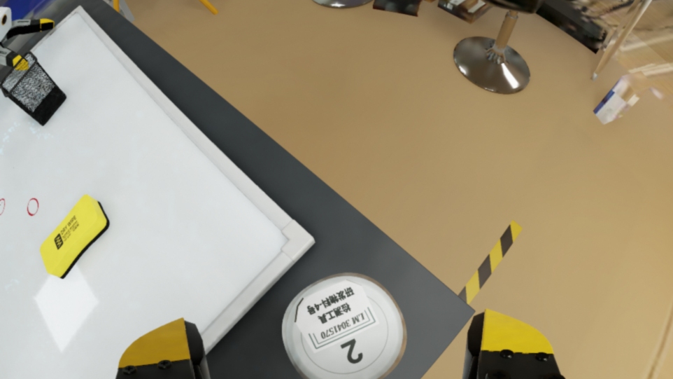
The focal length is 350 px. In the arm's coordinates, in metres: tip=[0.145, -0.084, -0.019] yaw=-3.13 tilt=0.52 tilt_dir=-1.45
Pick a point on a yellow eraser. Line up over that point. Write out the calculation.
Yellow eraser: at (56, 262)
Going straight down, the gripper lands at: (335, 322)
Gap right in the picture ≈ -0.360 m
Gap up in the picture ≈ 0.076 m
Picture right, in the arm's axes = (cos(yaw), sin(yaw)) = (cos(-3.13), sin(-3.13)) = (-1.000, -0.012)
Picture up, in the arm's axes = (-sin(yaw), cos(yaw)) = (0.012, -1.000)
Move = gap right · picture right + gap up · picture up = -0.360 · (-1.000, -0.012) + 0.076 · (0.012, -1.000) = (0.361, -0.072) m
Target = tip + move = (0.145, -0.084) + (0.361, -0.072) = (0.506, -0.156) m
Length of the move = √(0.361² + (-0.072)²) = 0.368 m
Lined up to begin with (within 0.02 m)? 0.368 ≥ 0.02, so no
